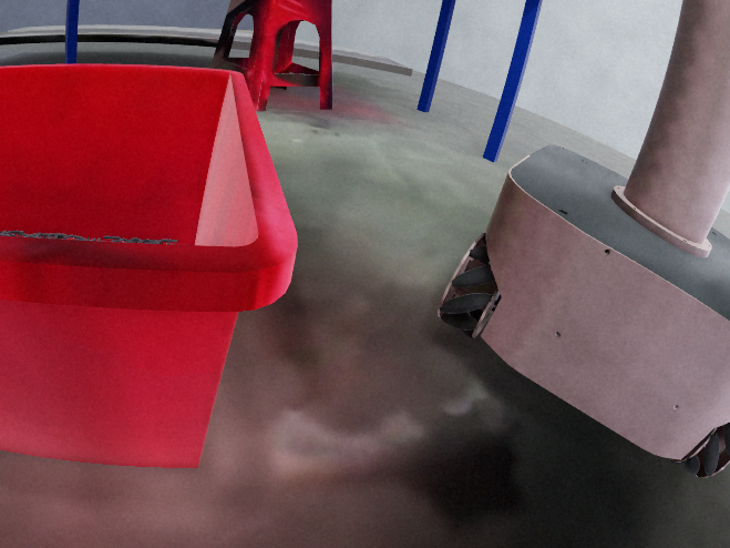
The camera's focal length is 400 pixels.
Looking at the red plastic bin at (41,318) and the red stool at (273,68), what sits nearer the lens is the red plastic bin.
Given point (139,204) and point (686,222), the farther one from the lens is point (139,204).
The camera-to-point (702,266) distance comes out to 16.1 inches.
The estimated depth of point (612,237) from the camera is 15.3 inches.
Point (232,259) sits 6.1 inches from the camera.
